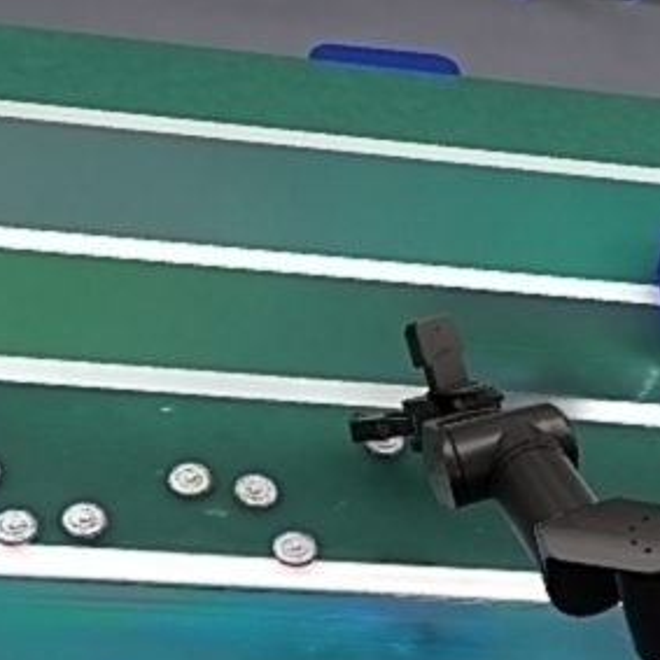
Input: From where the camera is, is the point at (115, 45) the more distant one compared to the point at (637, 369)? (Y/N)
Output: Y.
Input: The point at (323, 523) is how far from the point at (115, 45)? Answer in centimeters. Reply in plain English.
Output: Straight line: 93 centimeters.
Input: How far is the point at (218, 162) from the point at (539, 141)? Answer in centimeters. Reply in plain English.
Output: That's roughly 48 centimeters.
Input: Say which is nearer to the lens: the point at (218, 162) or the point at (323, 523). Reply in plain English.
Output: Should be the point at (323, 523).
Input: What's nearer the camera in this picture, the point at (539, 141) or the point at (271, 493)? Reply in plain English.
Output: The point at (271, 493) is the nearer one.
